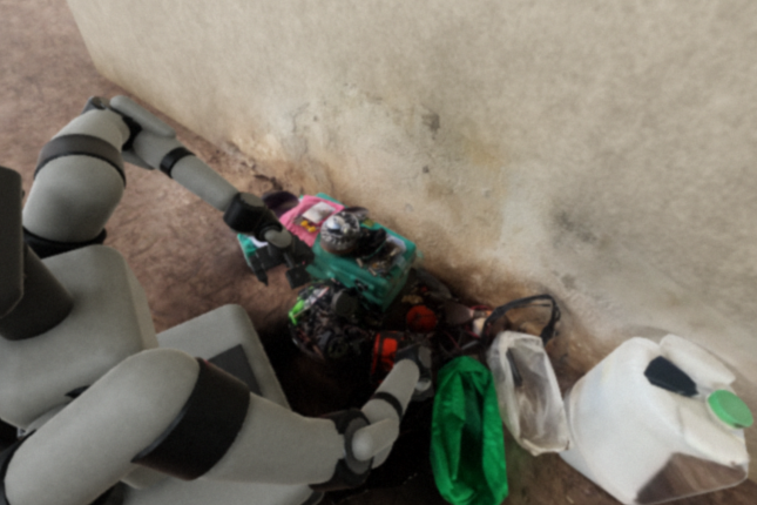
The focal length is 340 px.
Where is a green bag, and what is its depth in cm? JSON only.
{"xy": [463, 485], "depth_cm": 76.6}
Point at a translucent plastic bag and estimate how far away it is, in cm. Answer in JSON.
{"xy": [521, 410], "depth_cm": 88.0}
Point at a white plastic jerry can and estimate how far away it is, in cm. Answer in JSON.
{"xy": [660, 448], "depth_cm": 68.3}
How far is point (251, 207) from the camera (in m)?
0.643
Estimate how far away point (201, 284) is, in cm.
109.9
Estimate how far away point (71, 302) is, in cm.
37.2
